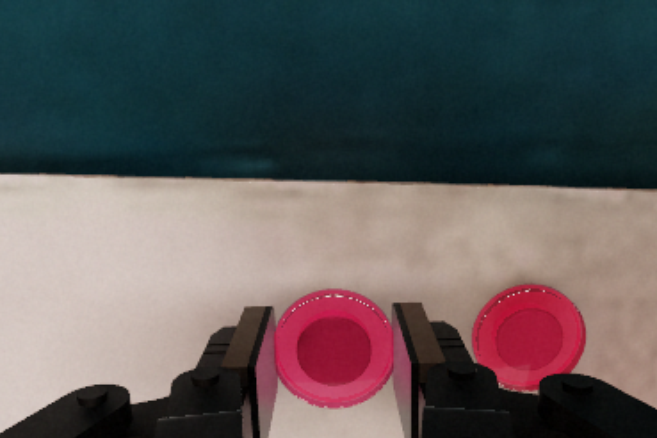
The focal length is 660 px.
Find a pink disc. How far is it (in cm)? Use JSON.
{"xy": [351, 335], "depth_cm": 15.4}
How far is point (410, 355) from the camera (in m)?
0.126
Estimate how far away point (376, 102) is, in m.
0.168
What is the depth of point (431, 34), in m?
0.164
